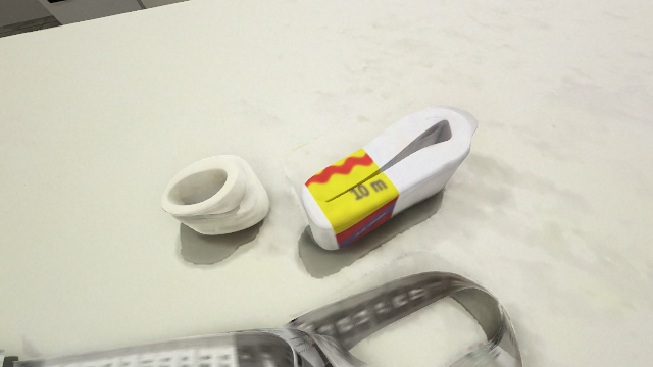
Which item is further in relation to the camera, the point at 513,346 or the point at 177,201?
the point at 177,201

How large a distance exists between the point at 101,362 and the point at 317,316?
0.11 m

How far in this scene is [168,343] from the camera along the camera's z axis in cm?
12.4

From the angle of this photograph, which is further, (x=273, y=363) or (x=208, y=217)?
(x=208, y=217)

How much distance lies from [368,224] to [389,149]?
0.134ft

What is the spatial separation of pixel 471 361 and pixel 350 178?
0.10 m

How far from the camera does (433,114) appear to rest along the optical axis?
13.4 centimetres

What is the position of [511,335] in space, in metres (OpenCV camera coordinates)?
(0.081, 0.067, 0.109)

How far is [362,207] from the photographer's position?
11.2 cm

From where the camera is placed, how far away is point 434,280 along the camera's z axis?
122mm

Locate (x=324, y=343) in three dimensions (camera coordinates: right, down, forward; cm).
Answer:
(-0.1, 7.5, 11.6)

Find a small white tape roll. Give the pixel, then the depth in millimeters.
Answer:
(231,202), 126 millimeters

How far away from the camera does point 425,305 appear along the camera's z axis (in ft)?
0.41

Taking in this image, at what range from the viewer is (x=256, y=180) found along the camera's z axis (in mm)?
142

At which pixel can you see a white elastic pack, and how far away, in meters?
(356, 192), 0.116 meters

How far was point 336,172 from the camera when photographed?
0.12 metres

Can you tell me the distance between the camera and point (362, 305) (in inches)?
4.88
